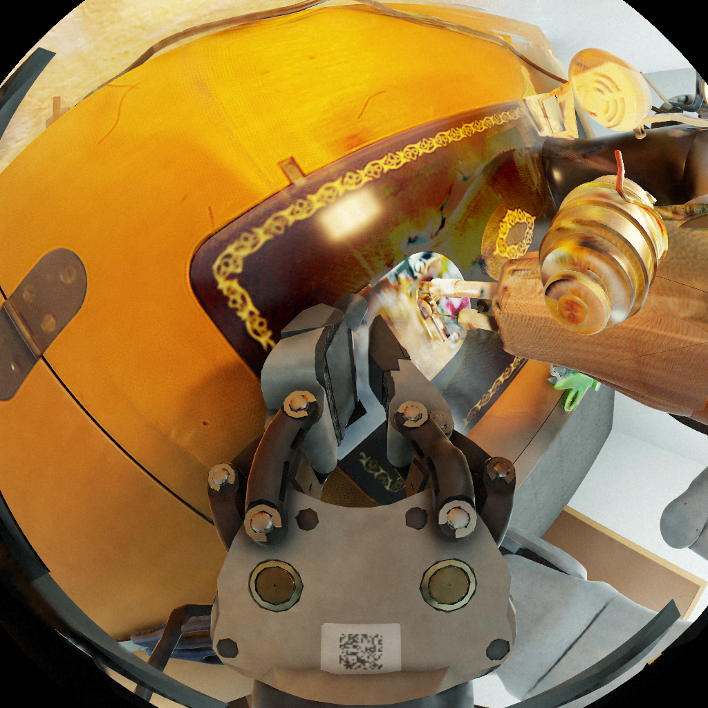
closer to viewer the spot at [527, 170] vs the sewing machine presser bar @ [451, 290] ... the sewing machine presser bar @ [451, 290]
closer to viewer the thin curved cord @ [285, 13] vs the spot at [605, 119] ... the thin curved cord @ [285, 13]
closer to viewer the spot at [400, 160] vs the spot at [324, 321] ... the spot at [324, 321]
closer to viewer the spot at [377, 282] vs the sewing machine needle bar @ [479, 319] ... the sewing machine needle bar @ [479, 319]
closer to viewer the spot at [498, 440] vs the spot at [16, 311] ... the spot at [16, 311]
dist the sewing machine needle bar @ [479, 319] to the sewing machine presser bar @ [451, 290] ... 17 millimetres
